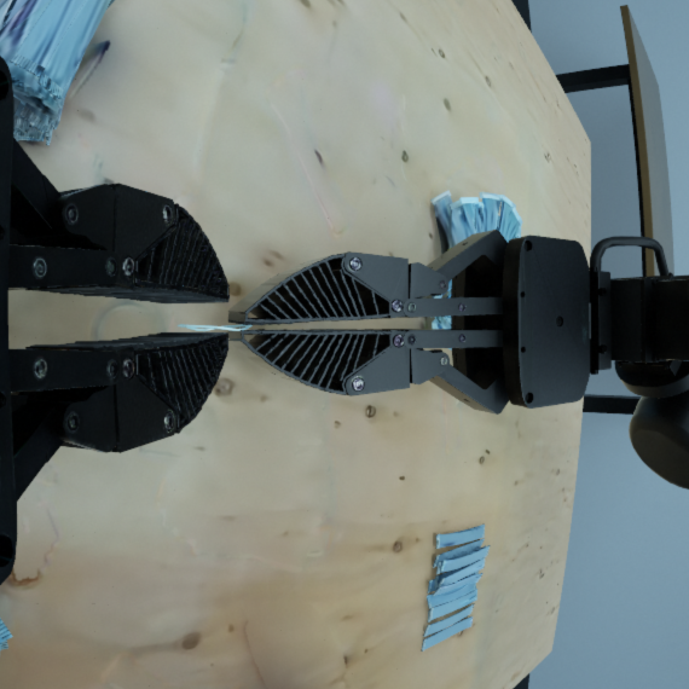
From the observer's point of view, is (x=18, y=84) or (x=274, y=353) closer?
(x=18, y=84)

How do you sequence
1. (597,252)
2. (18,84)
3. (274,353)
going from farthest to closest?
(597,252) > (274,353) > (18,84)

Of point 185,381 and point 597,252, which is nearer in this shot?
point 185,381

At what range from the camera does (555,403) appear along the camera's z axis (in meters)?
0.249

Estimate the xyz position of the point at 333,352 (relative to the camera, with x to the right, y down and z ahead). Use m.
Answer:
(-0.004, 0.003, 0.218)

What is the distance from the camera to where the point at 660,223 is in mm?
1685

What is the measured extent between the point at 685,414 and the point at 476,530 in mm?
214

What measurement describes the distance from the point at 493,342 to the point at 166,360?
154 mm

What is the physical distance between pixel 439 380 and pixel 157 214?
0.150 m

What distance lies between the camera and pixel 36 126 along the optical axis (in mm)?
153

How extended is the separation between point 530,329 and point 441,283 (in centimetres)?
4.6

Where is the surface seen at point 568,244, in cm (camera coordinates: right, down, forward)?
(10.6, -4.8, 24.9)

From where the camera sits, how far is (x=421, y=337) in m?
0.233

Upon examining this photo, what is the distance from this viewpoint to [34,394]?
12.1 centimetres

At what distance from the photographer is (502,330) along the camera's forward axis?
251 millimetres

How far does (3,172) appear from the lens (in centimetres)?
7.2

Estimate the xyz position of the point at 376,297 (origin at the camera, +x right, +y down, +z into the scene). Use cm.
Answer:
(1.3, -1.9, 22.9)

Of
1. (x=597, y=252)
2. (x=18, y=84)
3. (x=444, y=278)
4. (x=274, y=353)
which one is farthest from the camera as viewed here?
(x=597, y=252)

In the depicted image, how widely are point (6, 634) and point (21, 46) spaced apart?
16.9cm

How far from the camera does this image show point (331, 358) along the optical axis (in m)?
0.217

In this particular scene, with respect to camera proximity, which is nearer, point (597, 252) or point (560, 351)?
point (560, 351)

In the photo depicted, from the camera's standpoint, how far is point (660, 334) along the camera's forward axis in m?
0.240

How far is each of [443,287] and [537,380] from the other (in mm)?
61
